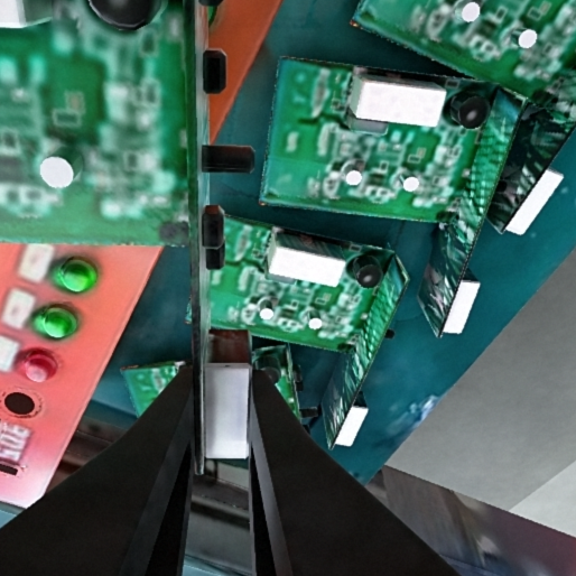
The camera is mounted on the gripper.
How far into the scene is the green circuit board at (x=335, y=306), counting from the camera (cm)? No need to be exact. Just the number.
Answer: 25
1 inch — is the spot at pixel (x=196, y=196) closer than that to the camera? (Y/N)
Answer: N.
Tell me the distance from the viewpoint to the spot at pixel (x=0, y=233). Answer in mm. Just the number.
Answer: 106
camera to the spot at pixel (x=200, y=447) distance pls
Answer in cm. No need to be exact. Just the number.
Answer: 11
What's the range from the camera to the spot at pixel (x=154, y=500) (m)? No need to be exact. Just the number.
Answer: 0.07
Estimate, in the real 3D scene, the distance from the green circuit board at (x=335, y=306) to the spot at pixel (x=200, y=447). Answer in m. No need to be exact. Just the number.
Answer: 0.15
